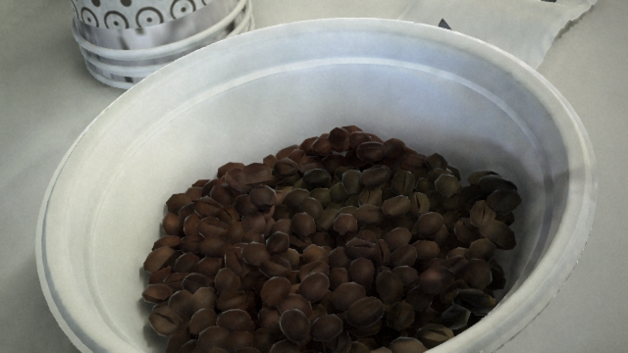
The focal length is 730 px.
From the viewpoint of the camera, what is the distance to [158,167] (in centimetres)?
24.9

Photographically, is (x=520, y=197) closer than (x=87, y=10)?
Yes

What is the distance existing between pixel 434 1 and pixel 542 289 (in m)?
0.225

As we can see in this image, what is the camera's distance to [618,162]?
27.1 cm

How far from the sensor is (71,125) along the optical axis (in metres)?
0.337

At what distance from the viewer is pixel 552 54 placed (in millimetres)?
327

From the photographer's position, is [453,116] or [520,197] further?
[453,116]

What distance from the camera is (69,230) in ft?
0.673

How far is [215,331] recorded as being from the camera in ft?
0.658

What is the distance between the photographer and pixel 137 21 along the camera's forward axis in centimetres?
32.7

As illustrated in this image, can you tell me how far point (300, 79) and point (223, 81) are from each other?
0.092ft

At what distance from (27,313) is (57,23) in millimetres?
214

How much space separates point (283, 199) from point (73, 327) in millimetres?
92

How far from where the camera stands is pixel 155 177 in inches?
9.79

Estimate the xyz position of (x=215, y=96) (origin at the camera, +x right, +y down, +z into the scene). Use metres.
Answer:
(-0.035, -0.028, 0.259)

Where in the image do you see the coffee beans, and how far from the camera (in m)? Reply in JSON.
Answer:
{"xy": [447, 240], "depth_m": 0.225}

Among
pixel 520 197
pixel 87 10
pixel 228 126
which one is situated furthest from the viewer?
pixel 87 10

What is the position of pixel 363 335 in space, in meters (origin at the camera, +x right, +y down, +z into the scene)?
(0.014, 0.044, 0.203)
